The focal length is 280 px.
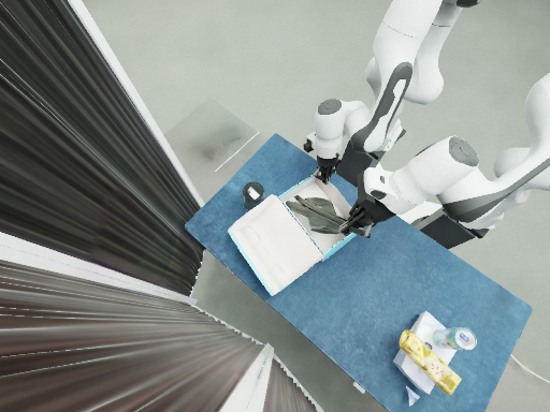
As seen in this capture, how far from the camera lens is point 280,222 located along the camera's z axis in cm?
104.4

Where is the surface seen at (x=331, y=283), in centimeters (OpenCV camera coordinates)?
(20.7, 28.6, 103.1)

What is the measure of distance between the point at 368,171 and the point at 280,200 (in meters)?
0.482

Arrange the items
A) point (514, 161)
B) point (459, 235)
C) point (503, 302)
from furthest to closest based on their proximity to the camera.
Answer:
point (459, 235) → point (503, 302) → point (514, 161)

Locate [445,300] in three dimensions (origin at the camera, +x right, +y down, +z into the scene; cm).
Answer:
(61.0, 34.1, 100.6)

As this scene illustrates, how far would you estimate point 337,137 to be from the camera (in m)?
0.874

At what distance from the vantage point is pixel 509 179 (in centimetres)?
55.0

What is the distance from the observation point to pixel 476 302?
39.55 inches

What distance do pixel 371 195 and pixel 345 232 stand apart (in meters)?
0.178

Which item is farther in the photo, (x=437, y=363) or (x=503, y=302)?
(x=503, y=302)

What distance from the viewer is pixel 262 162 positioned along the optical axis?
1.234 m

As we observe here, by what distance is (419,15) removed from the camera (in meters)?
0.629

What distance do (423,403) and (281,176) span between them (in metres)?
0.928

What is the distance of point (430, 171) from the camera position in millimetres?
529

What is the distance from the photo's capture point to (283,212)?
1045mm

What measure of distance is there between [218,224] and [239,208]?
4.11 inches

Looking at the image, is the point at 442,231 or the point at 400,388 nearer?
the point at 400,388
